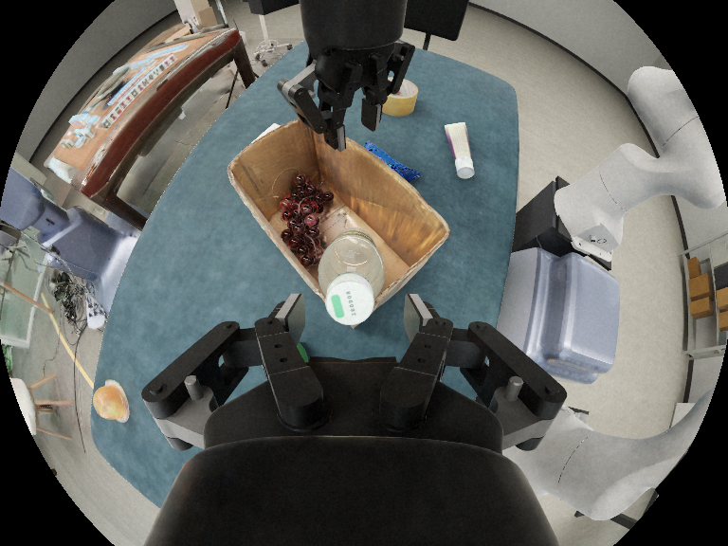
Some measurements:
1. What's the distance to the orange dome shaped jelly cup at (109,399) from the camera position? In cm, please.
The distance between the lens and the orange dome shaped jelly cup at (109,399) is 26.5 cm.
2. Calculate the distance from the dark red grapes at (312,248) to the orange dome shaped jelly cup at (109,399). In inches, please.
The real-world distance between the dark red grapes at (312,248) and the orange dome shaped jelly cup at (109,399) is approximately 19.8 in.
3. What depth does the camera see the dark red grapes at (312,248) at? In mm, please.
The estimated depth of the dark red grapes at (312,248) from the camera is 373 mm.
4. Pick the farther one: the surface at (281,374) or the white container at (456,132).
Seen from the camera, of the surface at (281,374) and the white container at (456,132) the further one is the white container at (456,132).
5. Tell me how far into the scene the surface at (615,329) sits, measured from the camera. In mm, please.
The surface at (615,329) appears at a camera distance of 346 mm.
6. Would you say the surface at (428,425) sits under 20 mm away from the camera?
no
